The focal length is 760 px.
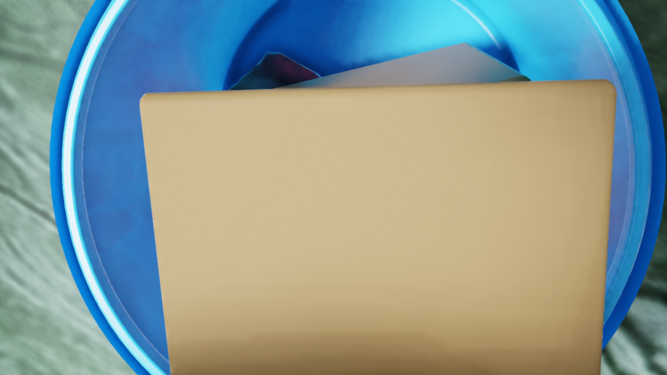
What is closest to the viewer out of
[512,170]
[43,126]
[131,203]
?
[512,170]

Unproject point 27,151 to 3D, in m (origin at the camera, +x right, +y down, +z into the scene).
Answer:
(-0.096, -0.011, 0.240)

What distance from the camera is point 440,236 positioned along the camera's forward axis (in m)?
0.08

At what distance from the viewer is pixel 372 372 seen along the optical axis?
85mm

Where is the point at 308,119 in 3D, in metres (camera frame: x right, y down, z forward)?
(-0.003, -0.007, 0.077)

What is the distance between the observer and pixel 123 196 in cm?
14.8

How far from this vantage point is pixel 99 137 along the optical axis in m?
0.14

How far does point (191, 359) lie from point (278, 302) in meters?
0.01

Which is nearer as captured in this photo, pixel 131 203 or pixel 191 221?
pixel 191 221

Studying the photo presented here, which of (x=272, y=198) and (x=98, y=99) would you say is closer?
(x=272, y=198)

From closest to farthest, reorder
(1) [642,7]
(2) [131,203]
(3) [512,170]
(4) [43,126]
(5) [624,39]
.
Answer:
(3) [512,170]
(5) [624,39]
(2) [131,203]
(1) [642,7]
(4) [43,126]

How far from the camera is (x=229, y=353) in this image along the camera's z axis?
8.6 centimetres

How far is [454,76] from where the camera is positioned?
0.563 feet

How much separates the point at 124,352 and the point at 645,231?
8.8 centimetres

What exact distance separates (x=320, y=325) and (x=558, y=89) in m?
0.04

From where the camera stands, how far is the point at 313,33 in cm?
22.4

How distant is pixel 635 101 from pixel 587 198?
4.0 cm

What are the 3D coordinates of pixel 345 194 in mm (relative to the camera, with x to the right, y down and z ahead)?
(1, 1, 79)

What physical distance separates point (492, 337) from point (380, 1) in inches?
6.11

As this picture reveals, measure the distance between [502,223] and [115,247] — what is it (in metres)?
0.08

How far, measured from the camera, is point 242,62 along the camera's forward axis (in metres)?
0.23

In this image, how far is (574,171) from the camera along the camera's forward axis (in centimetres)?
7.6
